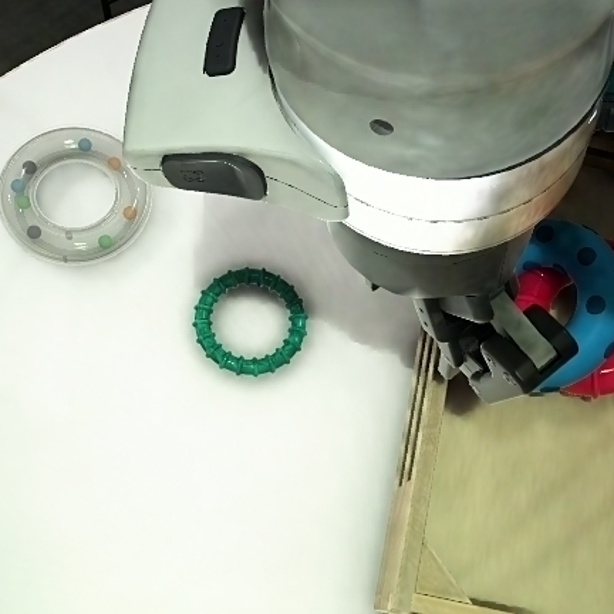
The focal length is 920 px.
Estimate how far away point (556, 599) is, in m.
0.491
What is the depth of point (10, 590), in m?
0.450
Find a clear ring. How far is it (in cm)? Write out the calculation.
Position in the image: (20, 171)
Endpoints: (32, 134), (109, 256)
Span in the image = sqrt((109 - 32)**2 + (256 - 134)**2) = 144 px
True span ~ 8.2 cm
Depth = focal length * true span / span in the image = 920 * 8.2 / 144 = 52.4 cm
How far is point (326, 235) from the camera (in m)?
0.540
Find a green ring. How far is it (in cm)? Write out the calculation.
Position in the image: (209, 346)
Endpoints: (209, 285), (291, 358)
Span in the image = sqrt((291 - 209)**2 + (358 - 285)**2) = 110 px
True span ~ 6.1 cm
Depth = focal length * true span / span in the image = 920 * 6.1 / 110 = 51.0 cm
